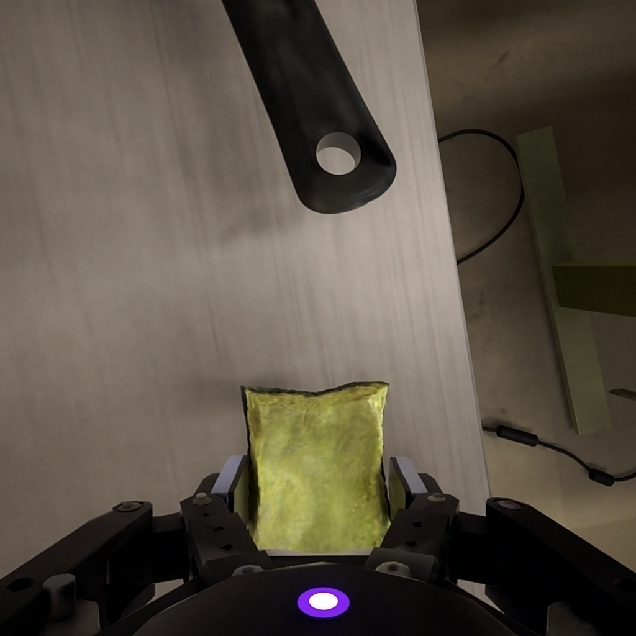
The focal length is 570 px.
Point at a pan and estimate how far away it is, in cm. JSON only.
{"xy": [300, 44], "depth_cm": 15.9}
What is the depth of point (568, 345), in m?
1.134
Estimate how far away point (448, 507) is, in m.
0.150
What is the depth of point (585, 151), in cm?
113.9
